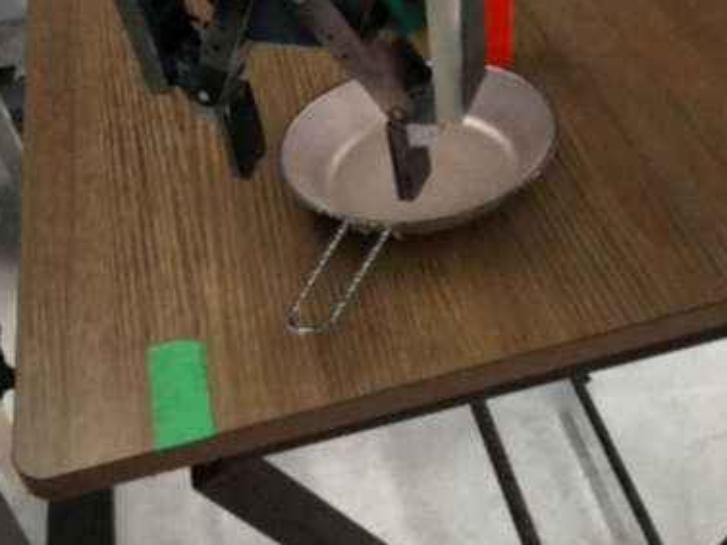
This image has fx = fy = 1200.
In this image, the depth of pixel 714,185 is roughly 55.1 cm.
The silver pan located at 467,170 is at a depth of 58.6 cm.
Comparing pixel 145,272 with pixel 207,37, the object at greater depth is pixel 145,272.
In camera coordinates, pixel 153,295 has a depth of 55.4 cm.
